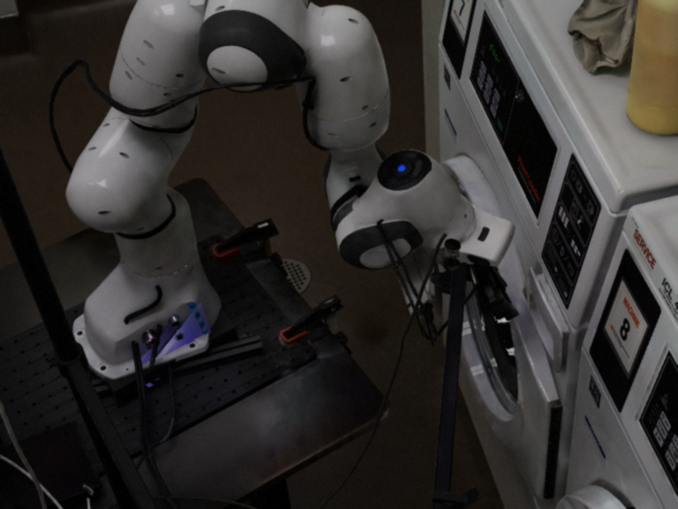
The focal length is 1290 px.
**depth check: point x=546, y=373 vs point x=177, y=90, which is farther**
Point x=546, y=373.

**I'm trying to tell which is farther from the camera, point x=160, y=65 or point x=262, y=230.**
Point x=262, y=230.

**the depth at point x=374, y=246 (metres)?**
1.69 m.

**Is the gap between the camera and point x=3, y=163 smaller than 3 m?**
Yep.

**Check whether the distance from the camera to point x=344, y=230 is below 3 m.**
Yep.

